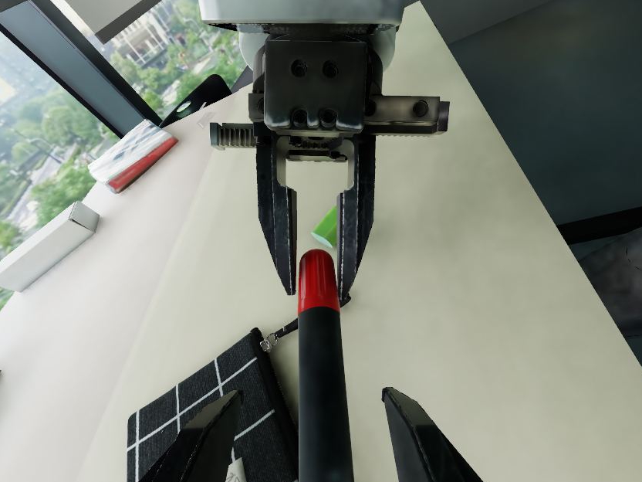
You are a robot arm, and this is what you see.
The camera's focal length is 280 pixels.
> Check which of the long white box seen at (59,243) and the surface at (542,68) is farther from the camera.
The surface at (542,68) sits farther back.
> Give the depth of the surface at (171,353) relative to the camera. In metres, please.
Its depth is about 0.269 metres.
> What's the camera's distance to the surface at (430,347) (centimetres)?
I'd estimate 18.1 centimetres.
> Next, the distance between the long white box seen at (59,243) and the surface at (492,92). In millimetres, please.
~1806 millimetres
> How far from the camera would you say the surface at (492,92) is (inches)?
About 57.2 inches from the camera.
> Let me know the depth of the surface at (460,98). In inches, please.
Estimated at 12.2 inches.
